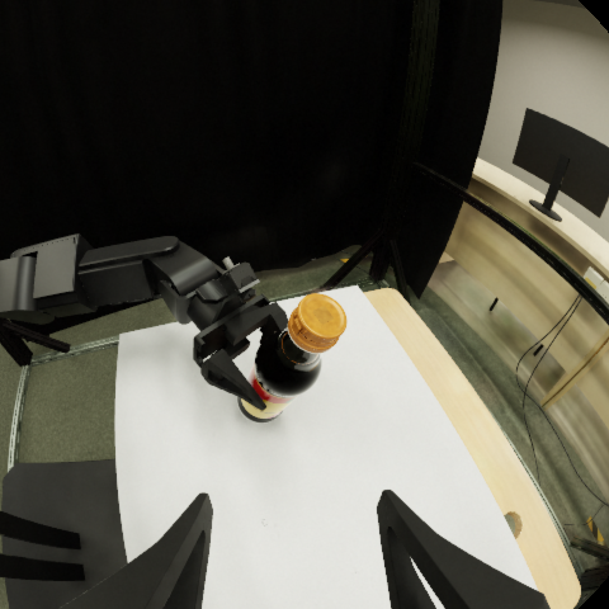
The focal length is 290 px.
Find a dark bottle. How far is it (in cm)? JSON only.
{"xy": [306, 336], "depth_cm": 21.0}
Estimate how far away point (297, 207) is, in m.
1.415
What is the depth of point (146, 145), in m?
0.930
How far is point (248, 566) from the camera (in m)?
0.241
